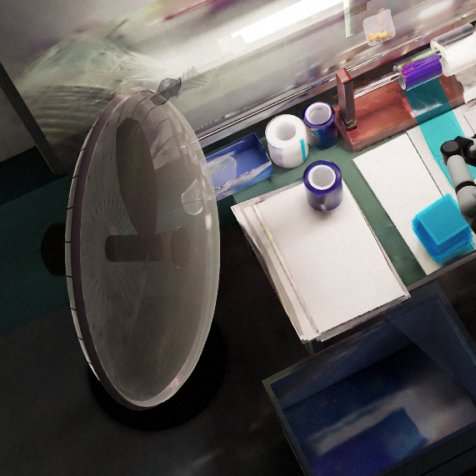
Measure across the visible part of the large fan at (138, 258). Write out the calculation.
Actual span ≈ 52.4 cm
Edge pixels: (44, 264), (219, 254)
Span in pixels = √((219 − 44)² + (264 − 254)²) = 175 px
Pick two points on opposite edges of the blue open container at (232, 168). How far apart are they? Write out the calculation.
Actual span ≈ 15.7 cm
Edge pixels: (226, 145), (246, 187)
Span in pixels = √((246 − 226)² + (187 − 145)²) = 47 px
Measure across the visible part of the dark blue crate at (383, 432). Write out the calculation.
Actual span ≈ 51.2 cm
Edge pixels: (350, 336), (423, 473)
Span in pixels = √((423 − 350)² + (473 − 336)²) = 155 px
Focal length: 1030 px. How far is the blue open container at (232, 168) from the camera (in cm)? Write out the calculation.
Depth = focal length × actual span ÷ span in pixels = 1030 × 15.7 ÷ 47 = 344.1 cm
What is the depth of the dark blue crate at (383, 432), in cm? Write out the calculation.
Depth = focal length × actual span ÷ span in pixels = 1030 × 51.2 ÷ 155 = 340.2 cm
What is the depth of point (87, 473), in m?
3.80
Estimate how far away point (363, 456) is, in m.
3.43
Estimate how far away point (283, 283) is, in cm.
326.0
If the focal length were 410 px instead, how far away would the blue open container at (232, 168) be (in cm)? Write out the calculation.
Depth = focal length × actual span ÷ span in pixels = 410 × 15.7 ÷ 47 = 137.0 cm
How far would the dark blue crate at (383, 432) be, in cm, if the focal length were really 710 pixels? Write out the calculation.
Depth = focal length × actual span ÷ span in pixels = 710 × 51.2 ÷ 155 = 234.5 cm
